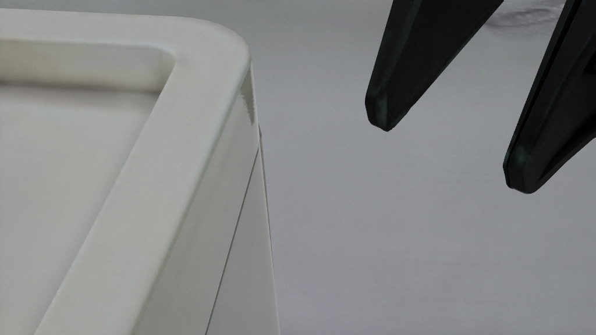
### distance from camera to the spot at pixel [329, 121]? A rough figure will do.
71 cm

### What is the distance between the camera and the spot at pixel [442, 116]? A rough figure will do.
70 cm

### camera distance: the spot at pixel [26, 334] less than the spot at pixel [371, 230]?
yep

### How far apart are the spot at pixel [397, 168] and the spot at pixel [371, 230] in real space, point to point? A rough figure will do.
4 cm

